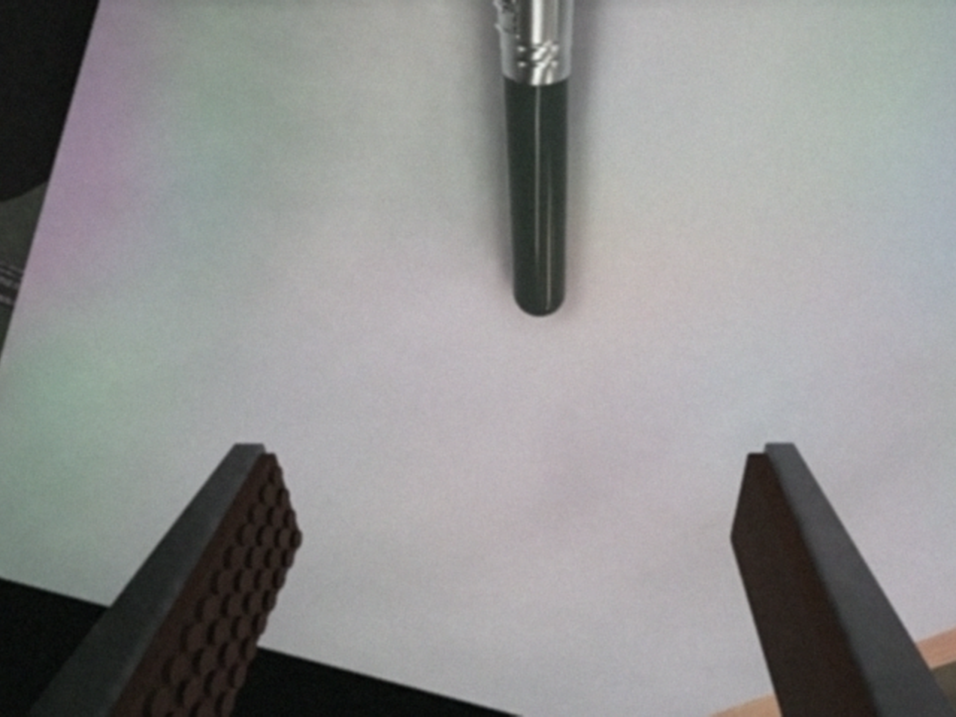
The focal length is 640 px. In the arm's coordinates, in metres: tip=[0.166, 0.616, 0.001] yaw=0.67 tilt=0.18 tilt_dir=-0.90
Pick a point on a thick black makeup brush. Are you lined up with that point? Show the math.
Thick black makeup brush: at (535, 63)
Going straight down, the gripper lands at: (532, 210)
Offset right in the image ≈ 0.002 m
Offset up in the image ≈ 0.039 m
Image right, in the arm's axes = (cos(yaw), sin(yaw)) = (cos(0.67), sin(0.67)) = (0.784, 0.621)
Image up, in the arm's axes = (-sin(yaw), cos(yaw)) = (-0.621, 0.784)
Move = offset right * image right + offset up * image up = 0.002 * (0.784, 0.621) + 0.039 * (-0.621, 0.784) = (-0.023, 0.032) m
Goal = tip + move = (0.166, 0.616) + (-0.023, 0.032) = (0.143, 0.648) m
Length of the move = sqrt((-0.023)^2 + 0.032^2) = 0.039 m
Lined up (within 0.02 m)? 0.039 >= 0.02, so no
